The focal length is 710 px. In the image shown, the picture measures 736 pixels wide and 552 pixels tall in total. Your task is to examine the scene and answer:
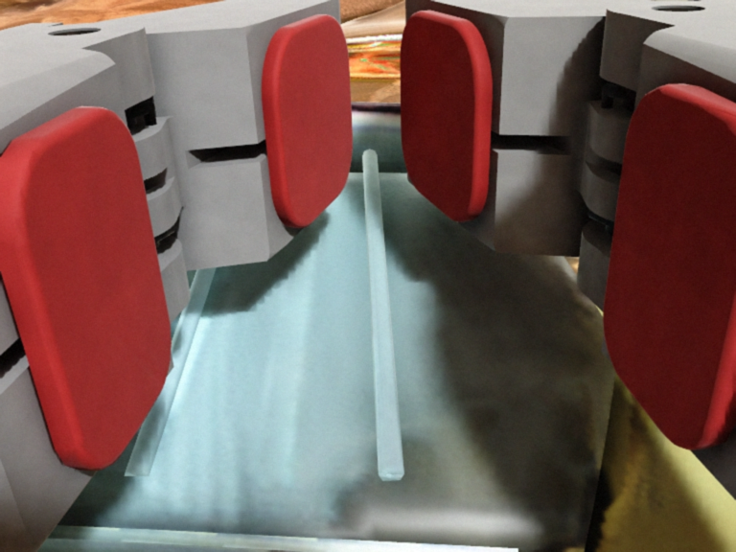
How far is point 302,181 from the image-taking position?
11.0 cm

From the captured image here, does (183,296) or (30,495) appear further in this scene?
(183,296)

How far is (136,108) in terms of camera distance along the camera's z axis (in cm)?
8.8

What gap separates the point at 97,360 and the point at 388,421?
5.2 cm

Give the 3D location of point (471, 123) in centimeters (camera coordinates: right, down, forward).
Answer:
(1.5, -2.2, 10.2)

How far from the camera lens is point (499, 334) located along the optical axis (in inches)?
4.82

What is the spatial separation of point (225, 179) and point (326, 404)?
38mm

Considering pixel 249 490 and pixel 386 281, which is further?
pixel 386 281

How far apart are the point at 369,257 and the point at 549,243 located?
42 millimetres

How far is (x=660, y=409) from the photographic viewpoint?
6.6 cm

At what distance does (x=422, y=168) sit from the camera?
0.404ft

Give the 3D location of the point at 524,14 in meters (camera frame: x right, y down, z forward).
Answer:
(0.021, -0.035, 0.094)

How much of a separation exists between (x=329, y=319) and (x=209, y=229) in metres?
0.032

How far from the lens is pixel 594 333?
12.4cm

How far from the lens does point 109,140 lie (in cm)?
6.3

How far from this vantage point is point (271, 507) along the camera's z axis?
9.6 centimetres

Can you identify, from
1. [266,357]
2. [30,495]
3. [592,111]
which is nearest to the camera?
[30,495]
